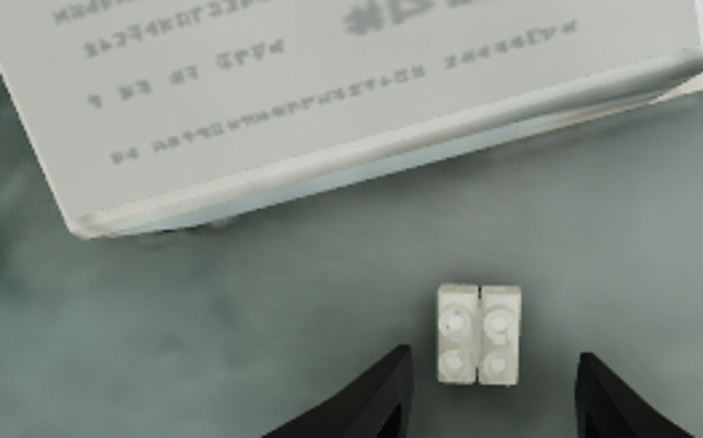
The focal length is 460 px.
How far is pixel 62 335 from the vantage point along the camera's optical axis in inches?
6.20

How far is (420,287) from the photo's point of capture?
12.1 centimetres

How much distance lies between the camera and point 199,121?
0.095m

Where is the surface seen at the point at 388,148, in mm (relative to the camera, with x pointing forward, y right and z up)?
(85, 8, 12)

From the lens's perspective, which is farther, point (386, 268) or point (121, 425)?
point (121, 425)

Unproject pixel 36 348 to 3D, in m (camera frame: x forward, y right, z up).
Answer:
(0.161, -0.087, -0.041)

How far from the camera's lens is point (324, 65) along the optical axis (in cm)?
8.6

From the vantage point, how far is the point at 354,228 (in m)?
0.126

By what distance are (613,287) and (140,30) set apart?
11.2 centimetres

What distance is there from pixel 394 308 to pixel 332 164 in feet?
0.169

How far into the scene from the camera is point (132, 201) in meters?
0.100

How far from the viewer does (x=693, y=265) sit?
0.097 m

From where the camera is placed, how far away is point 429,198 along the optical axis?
0.391 ft

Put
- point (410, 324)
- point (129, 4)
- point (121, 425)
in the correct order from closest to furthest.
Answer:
point (129, 4)
point (410, 324)
point (121, 425)

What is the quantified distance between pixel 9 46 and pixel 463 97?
0.080 m

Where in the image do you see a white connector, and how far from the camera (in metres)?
[487,348], 0.105 metres

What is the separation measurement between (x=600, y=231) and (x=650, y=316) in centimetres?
2.7
